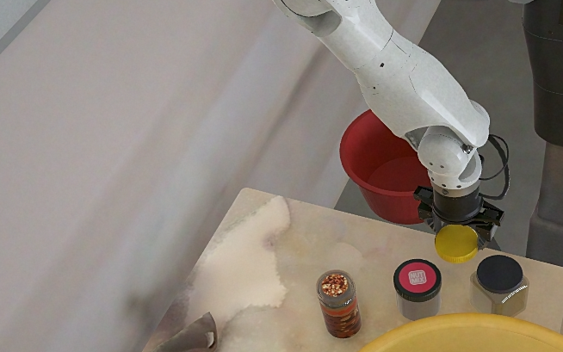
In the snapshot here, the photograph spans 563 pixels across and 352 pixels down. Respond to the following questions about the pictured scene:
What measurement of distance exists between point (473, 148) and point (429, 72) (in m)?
0.138

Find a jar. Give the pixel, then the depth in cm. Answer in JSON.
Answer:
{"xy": [349, 325], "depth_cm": 128.2}

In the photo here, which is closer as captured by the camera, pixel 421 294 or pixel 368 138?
pixel 421 294

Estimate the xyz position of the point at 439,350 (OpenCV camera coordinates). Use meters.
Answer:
(0.245, 0.272, 1.163)

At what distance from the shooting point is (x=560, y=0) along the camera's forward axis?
1.066 m

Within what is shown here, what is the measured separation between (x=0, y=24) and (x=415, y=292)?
2.537 feet

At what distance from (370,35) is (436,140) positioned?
0.186 metres

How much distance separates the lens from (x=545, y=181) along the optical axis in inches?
55.01

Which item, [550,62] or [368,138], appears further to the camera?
[368,138]

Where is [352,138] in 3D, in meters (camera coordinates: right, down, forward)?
(0.220, -0.114, 2.337)

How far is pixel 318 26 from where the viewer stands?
1020 millimetres

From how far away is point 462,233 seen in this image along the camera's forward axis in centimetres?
128.9

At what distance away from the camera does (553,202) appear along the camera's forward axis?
1.427 meters

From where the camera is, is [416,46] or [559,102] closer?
[416,46]

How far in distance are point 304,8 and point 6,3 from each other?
428 mm

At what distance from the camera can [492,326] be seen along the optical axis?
1.130m

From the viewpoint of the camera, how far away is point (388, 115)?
3.482ft

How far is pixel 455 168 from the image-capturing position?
42.10 inches
